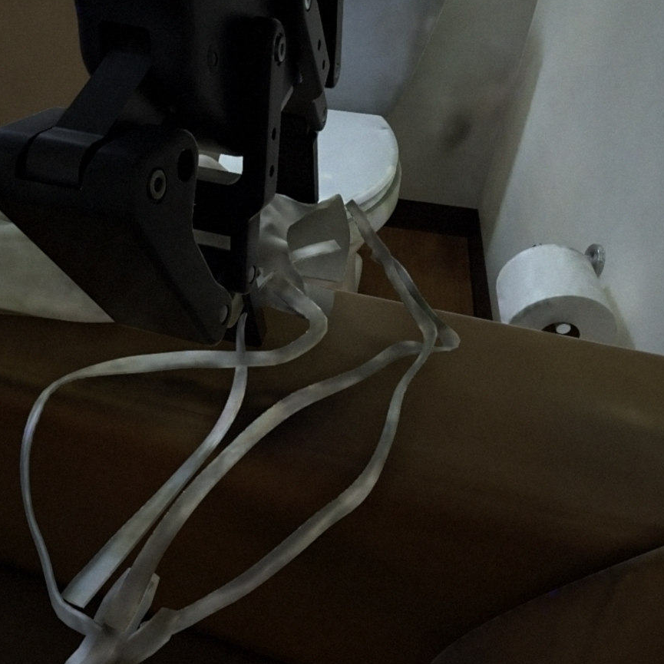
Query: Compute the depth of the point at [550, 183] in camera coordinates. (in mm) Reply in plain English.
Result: The depth is 858 mm.
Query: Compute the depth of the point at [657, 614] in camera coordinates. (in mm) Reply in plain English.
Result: Somewhere near 128 mm.
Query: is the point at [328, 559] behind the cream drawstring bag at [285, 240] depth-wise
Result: Yes
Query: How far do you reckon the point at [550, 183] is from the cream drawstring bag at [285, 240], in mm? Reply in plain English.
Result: Roughly 848 mm.
